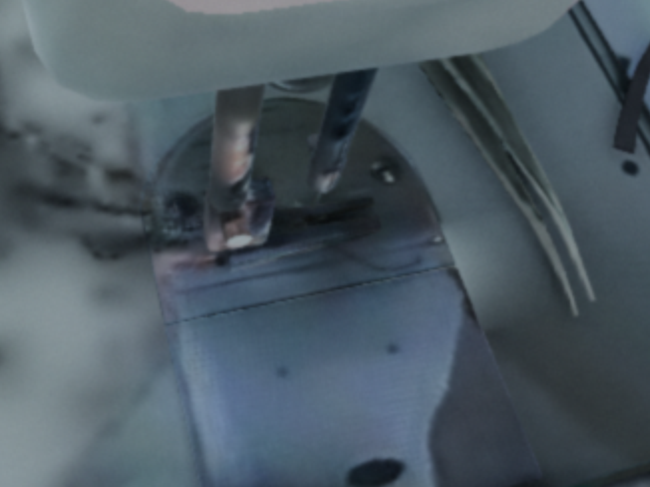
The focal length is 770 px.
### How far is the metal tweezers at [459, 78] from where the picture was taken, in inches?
7.1

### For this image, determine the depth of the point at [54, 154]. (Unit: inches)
6.5

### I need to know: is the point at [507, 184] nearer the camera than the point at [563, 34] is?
Yep

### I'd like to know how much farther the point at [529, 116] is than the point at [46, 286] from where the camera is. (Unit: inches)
1.6

